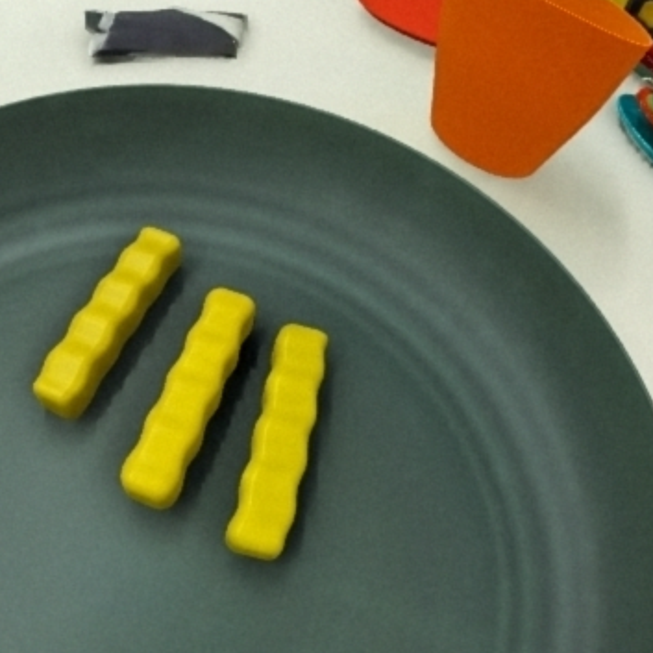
Query: How far away from the viewer does the dark cloth scrap seen at (x=160, y=26) sit? Report lengths in metres. Round it. Leave out the unit.
Result: 0.22
Query: Give me the depth of the spot at (x=139, y=431). Report lengths in metres. Round it. Leave out the unit.
Result: 0.11
Query: How far is the orange cup seen at (x=550, y=49) from me, looking through this camera? Report lengths in metres. Round it. Leave out the unit.
Result: 0.15
